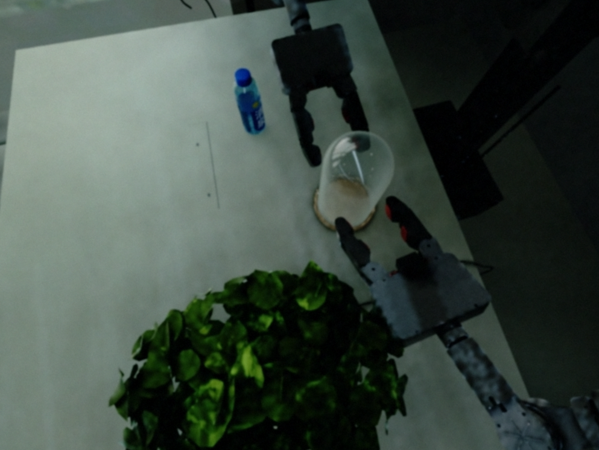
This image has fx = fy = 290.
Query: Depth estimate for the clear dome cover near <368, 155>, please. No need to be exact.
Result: 0.55 m
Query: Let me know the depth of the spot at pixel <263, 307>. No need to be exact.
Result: 0.48 m
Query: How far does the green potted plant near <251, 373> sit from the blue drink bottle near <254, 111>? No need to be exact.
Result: 0.64 m
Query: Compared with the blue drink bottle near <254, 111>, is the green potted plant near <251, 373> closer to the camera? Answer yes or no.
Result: yes
